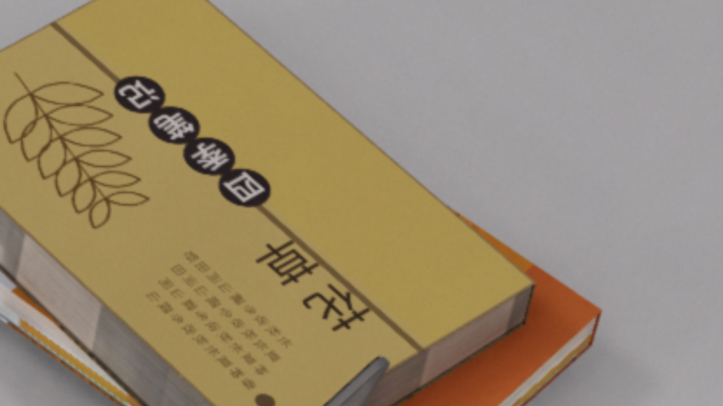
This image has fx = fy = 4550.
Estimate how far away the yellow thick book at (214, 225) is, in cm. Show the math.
Actual span ≈ 20.5 cm
Endpoints: (20, 40), (400, 403)
Span in the image = √((400 - 20)² + (403 - 40)²) = 526 px
Depth = focal length × actual span / span in the image = 4550 × 20.5 / 526 = 177.3 cm
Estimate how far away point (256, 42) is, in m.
1.749
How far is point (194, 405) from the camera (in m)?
1.628
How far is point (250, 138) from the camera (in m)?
1.714
